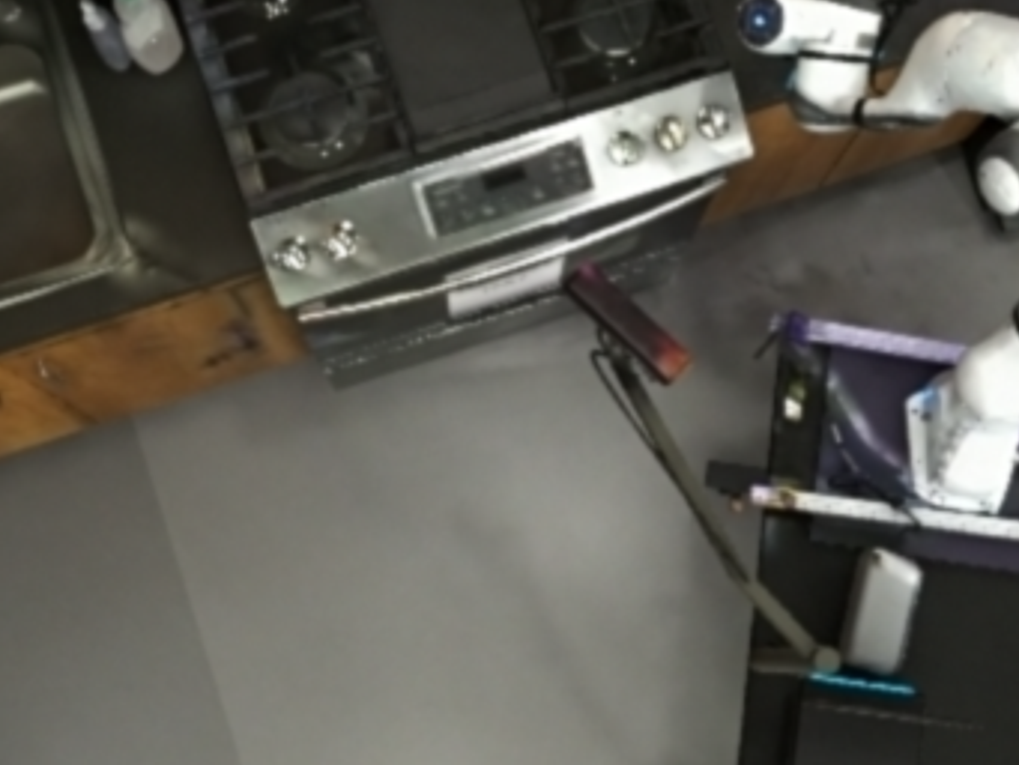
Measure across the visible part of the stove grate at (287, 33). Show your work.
True span ≈ 25.5 cm
Endpoints: (199, 62), (364, 8)
Span in pixels = √((364 − 199)² + (62 − 8)²) = 174 px
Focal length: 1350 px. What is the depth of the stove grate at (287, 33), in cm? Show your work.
Depth = focal length × true span ÷ span in pixels = 1350 × 25.5 ÷ 174 = 197.8 cm
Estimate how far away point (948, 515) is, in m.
2.048
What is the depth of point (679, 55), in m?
2.084
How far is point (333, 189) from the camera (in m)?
1.992
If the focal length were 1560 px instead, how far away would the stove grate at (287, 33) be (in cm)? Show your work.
Depth = focal length × true span ÷ span in pixels = 1560 × 25.5 ÷ 174 = 228.6 cm
